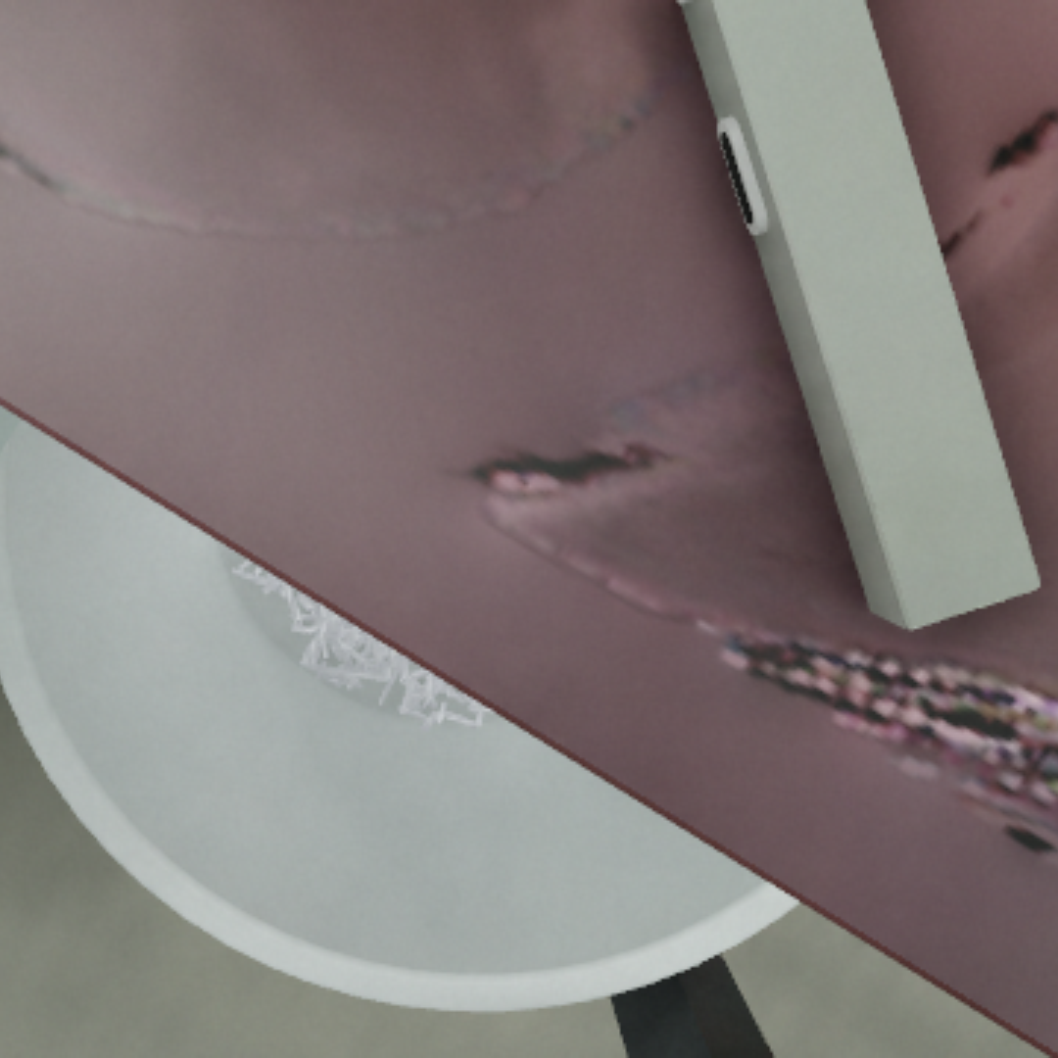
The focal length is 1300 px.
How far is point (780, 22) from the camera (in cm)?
13.4
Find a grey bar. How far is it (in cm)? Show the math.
Pixel: (862, 218)
Endpoints: (778, 320), (945, 270)
Size in the image = √((945 − 778)² + (320 − 270)²) = 174 px
Actual size ≈ 1.8 cm
Distance from the camera = focal length × actual size / size in the image = 1300 × 1.8 / 174 = 13.4 cm
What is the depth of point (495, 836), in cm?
70.7
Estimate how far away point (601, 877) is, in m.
0.631
